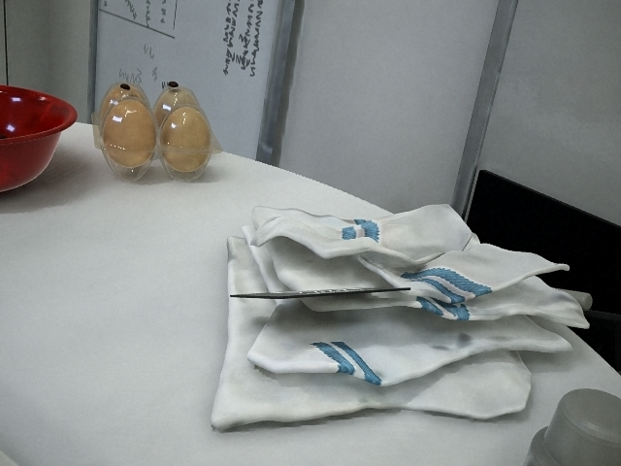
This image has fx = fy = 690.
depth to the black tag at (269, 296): 30.9 centimetres
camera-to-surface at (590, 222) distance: 63.7 centimetres
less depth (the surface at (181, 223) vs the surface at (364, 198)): the surface at (181, 223)
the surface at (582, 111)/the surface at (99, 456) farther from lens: the surface at (582, 111)
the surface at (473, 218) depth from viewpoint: 74.0 centimetres
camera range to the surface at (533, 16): 66.6 centimetres
